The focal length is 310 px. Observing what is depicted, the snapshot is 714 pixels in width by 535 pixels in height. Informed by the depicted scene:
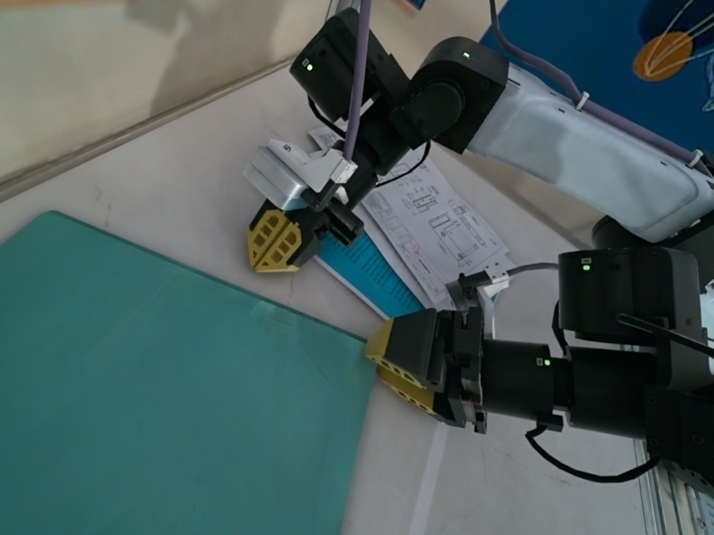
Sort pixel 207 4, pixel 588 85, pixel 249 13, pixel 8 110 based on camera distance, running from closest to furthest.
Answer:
pixel 8 110
pixel 207 4
pixel 249 13
pixel 588 85

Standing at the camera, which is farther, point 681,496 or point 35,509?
point 681,496

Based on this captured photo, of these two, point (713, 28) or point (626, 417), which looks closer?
point (626, 417)

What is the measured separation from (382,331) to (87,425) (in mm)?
208

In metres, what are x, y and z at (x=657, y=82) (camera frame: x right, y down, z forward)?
(0.447, -0.276, 0.464)

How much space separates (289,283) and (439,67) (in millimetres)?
227

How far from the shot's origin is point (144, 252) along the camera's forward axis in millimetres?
266

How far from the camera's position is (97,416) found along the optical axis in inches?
7.93

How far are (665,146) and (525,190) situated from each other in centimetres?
43.6

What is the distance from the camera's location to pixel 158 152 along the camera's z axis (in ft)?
1.094

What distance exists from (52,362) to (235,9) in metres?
0.402

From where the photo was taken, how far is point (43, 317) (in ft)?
0.710

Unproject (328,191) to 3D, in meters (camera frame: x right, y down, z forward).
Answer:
(-0.020, -0.052, 0.216)

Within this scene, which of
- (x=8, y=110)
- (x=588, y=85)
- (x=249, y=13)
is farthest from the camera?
(x=588, y=85)

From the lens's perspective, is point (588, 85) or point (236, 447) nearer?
point (236, 447)

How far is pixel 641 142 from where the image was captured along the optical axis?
23.6 centimetres

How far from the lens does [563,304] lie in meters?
0.228

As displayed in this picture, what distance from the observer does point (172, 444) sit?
210mm

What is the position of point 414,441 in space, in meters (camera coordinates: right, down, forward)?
(0.054, 0.164, 0.293)

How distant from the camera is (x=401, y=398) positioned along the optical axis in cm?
30.9

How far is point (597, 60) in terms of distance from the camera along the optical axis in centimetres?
47.5

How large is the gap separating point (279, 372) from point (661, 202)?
0.331 meters

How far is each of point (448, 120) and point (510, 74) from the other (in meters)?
0.059
